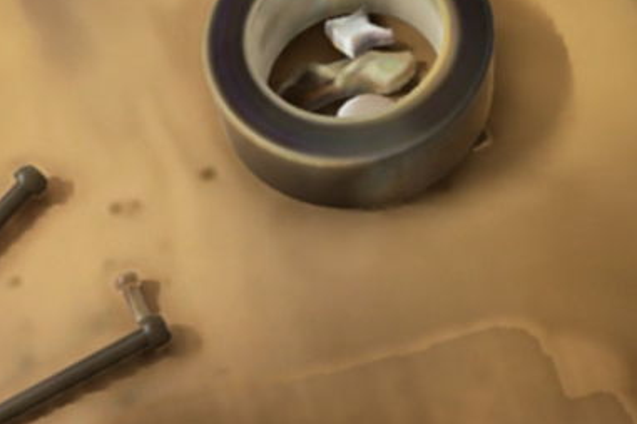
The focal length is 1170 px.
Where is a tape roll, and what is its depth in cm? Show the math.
Location: (263, 121)
Endpoints: (214, 98), (491, 98)
Size in pixels = 491 - 214 = 277 px
Actual size: about 5.3 cm
Distance = focal length * actual size / size in pixels = 1170 * 5.3 / 277 = 22.4 cm
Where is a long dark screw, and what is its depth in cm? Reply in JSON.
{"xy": [17, 196], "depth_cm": 23.6}
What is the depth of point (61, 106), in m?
0.249
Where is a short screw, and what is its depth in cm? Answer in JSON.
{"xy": [127, 286], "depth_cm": 22.8}
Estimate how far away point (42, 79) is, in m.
0.251
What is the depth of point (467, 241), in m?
0.228
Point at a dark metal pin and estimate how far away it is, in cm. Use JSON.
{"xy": [79, 374], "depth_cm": 22.2}
